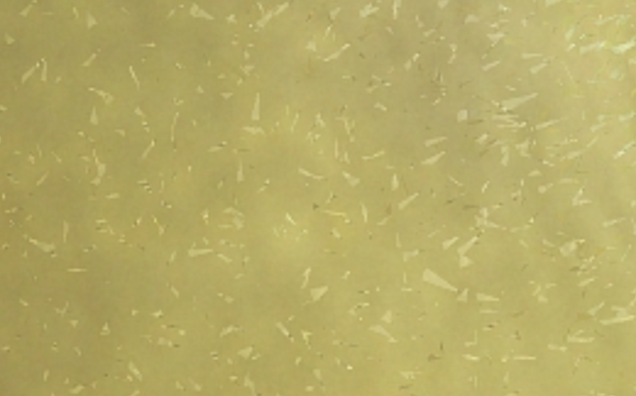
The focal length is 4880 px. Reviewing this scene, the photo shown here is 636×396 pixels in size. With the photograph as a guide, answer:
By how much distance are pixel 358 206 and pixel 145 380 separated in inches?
0.84

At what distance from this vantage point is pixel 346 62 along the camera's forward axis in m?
0.381

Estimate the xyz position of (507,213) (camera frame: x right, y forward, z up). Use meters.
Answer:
(0.015, 0.385, -0.001)

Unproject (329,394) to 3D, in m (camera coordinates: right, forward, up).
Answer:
(0.001, 0.377, -0.015)

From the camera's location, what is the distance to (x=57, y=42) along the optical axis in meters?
0.379

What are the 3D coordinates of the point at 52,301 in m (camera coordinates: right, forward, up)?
(-0.020, 0.375, -0.008)

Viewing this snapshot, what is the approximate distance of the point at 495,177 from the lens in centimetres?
38.5

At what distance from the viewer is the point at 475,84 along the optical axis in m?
0.386

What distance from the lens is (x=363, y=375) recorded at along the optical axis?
37.8cm

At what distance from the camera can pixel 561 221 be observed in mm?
388

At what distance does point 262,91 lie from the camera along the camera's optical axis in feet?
1.242

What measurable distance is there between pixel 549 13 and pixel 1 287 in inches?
2.07

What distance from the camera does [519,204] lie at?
386 millimetres

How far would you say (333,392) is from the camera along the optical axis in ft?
1.238
